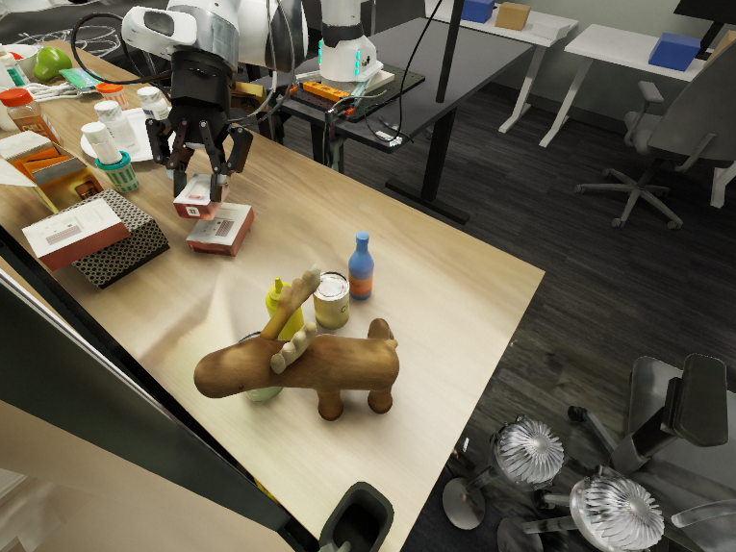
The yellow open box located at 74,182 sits 51.9 centimetres from the camera.
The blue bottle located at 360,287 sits 45.4 centimetres from the camera.
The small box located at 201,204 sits 46.7 centimetres from the camera.
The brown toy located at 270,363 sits 27.3 centimetres from the camera.
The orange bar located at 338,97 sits 101.3 centimetres from the camera.
